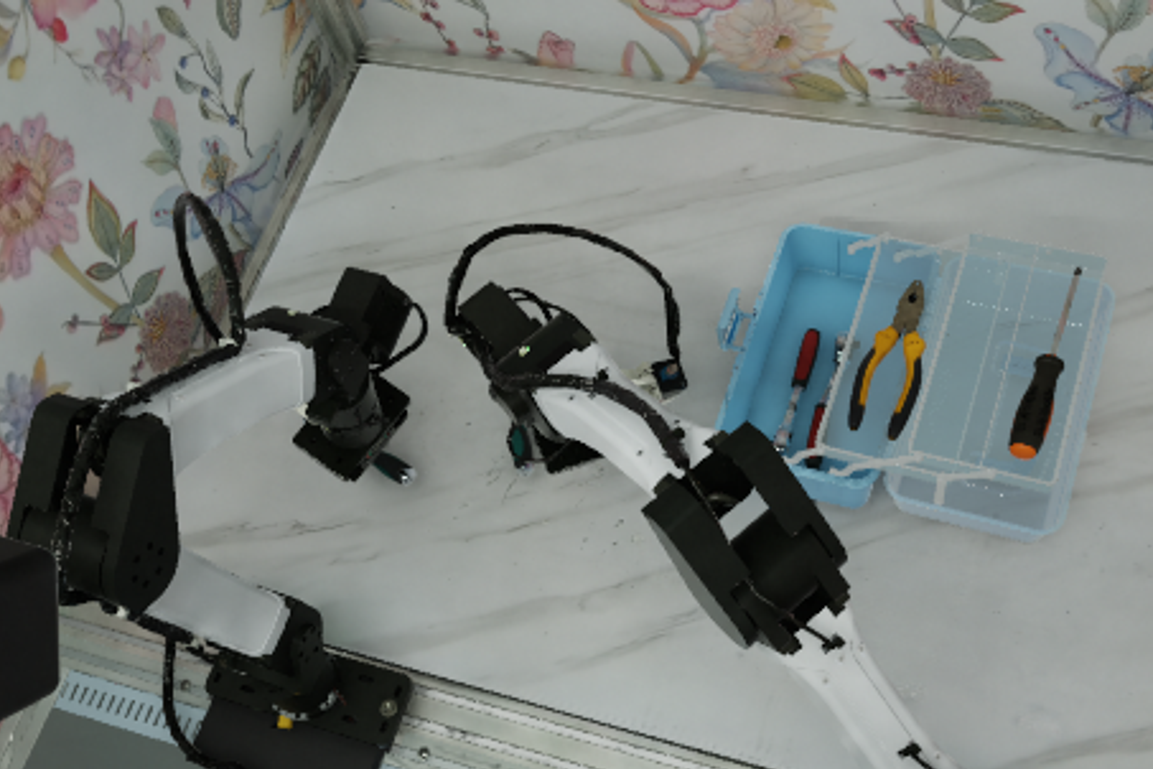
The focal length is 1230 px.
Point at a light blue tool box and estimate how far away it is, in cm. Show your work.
Pixel: (988, 373)
Edge pixels: (715, 329), (1091, 402)
Size in pixels = sqrt((1091 - 715)**2 + (402 - 329)**2) = 383 px
Actual size ~ 35.4 cm
Distance = focal length * actual size / size in pixels = 1230 * 35.4 / 383 = 113.7 cm
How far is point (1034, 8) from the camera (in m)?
1.187
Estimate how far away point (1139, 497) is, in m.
1.127
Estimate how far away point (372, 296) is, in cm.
104.8
